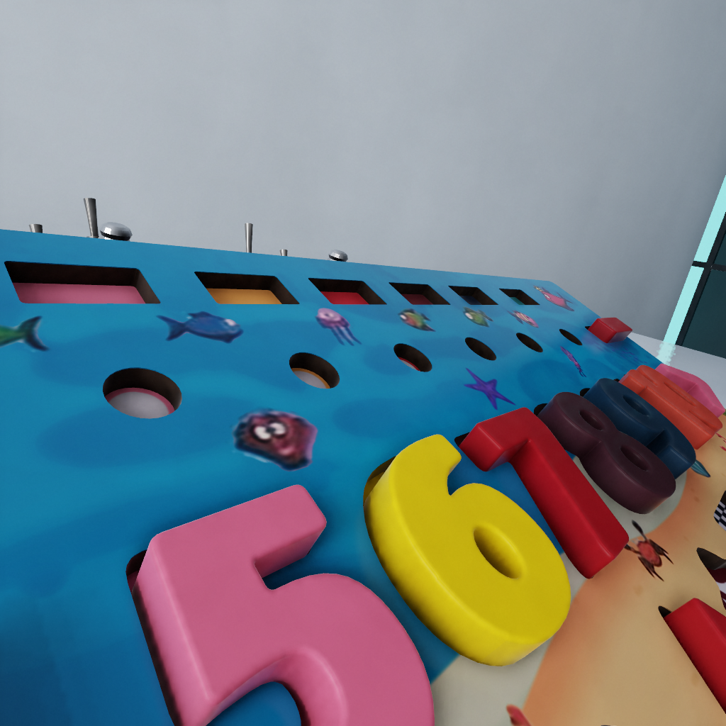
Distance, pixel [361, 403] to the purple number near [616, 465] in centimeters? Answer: Roughly 6.9 cm.
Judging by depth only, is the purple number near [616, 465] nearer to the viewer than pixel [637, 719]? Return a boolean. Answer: false
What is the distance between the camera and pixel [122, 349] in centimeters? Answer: It's roughly 8.6 cm from the lens.
